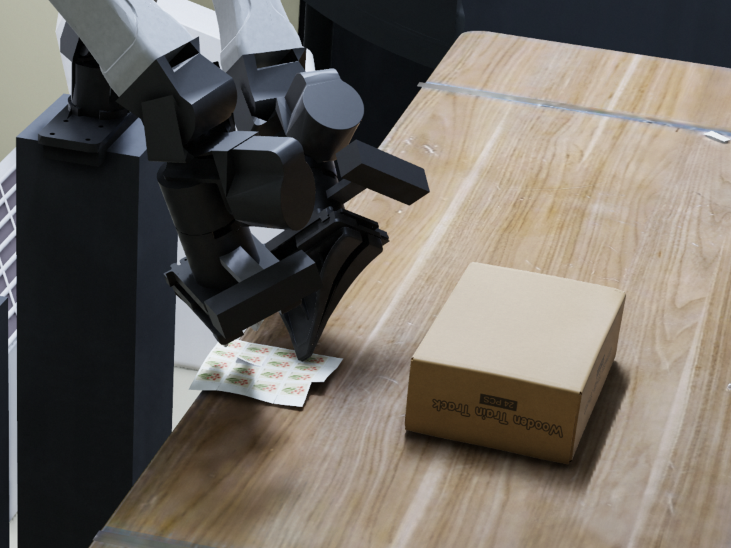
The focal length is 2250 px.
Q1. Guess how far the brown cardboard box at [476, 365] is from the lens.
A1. 1.84 m

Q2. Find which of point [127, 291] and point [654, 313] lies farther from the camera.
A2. point [127, 291]

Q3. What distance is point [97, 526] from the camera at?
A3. 2.60 m

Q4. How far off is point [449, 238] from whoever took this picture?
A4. 2.24 m

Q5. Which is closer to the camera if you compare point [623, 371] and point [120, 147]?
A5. point [623, 371]

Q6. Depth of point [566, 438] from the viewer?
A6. 1.84 m

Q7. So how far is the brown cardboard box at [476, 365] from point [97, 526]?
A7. 0.88 m

